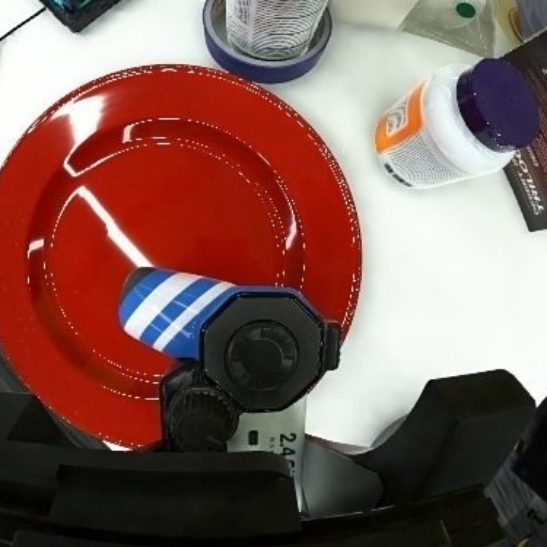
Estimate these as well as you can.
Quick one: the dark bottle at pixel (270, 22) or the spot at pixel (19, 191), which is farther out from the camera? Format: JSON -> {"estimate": "spot at pixel (19, 191)"}
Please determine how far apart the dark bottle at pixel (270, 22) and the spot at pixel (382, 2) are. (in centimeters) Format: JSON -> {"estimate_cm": 10.0}
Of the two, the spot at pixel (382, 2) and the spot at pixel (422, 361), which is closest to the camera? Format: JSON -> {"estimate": "spot at pixel (382, 2)"}
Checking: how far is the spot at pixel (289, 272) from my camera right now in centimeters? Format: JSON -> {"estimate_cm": 23.6}
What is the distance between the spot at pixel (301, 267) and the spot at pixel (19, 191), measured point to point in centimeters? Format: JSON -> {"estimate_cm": 19.8}
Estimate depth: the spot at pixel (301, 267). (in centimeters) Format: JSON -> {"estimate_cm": 23.2}
